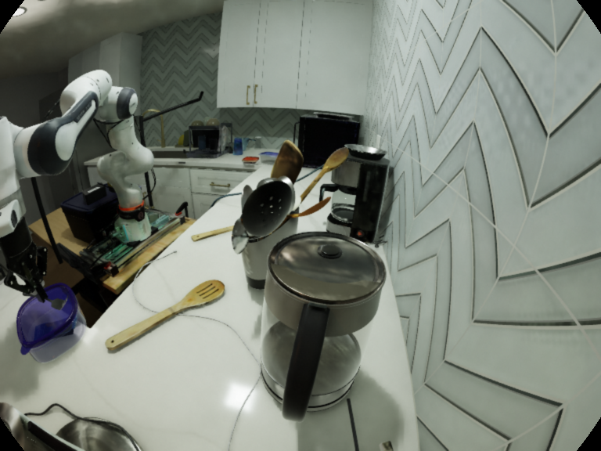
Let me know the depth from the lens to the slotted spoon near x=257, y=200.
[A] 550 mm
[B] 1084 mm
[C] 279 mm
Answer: C
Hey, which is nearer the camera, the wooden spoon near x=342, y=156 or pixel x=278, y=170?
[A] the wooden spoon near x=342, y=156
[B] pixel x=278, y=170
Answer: B
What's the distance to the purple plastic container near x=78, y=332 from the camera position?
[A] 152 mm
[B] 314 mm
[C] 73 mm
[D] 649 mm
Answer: B
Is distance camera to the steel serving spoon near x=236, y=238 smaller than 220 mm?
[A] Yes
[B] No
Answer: B
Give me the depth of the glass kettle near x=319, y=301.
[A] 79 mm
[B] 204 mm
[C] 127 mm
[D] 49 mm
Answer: B
